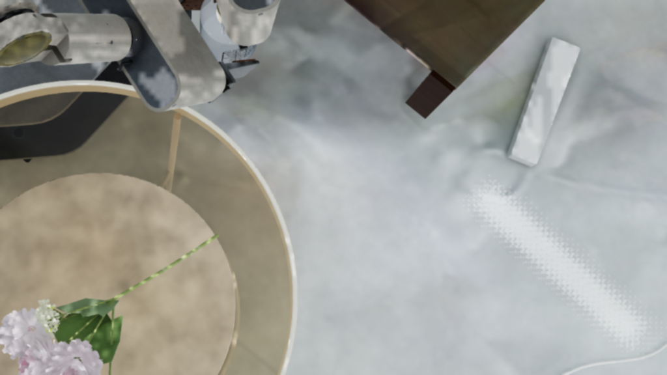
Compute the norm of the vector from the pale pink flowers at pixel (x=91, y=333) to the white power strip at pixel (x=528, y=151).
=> Measured in 3D, the distance from the pale pink flowers at pixel (x=91, y=333) to the white power strip at pixel (x=528, y=151) is 1.02 metres.
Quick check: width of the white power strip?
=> To grasp the white power strip, the gripper must open about 0.07 metres.
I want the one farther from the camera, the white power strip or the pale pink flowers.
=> Comparing the pale pink flowers and the white power strip, the more distant object is the white power strip.
